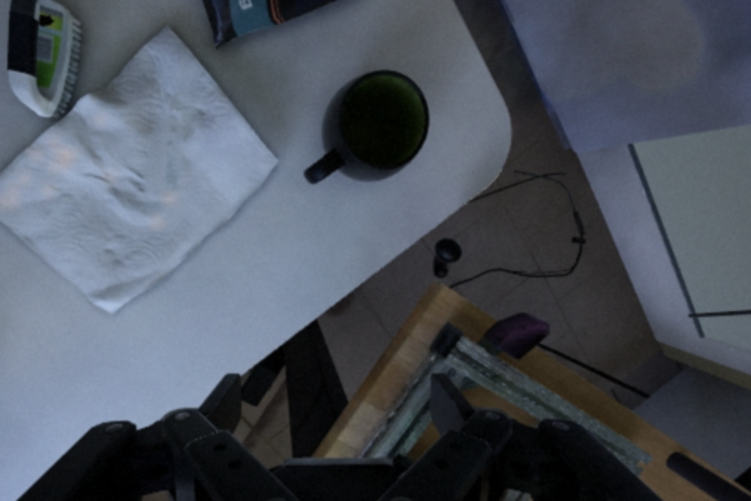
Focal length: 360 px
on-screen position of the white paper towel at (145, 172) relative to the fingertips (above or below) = Above
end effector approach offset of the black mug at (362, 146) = 30 centimeters
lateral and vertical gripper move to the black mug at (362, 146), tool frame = 3 centimeters to the right, 18 centimeters up
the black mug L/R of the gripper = Right
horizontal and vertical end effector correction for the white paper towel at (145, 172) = 22 centimeters to the left, 14 centimeters up
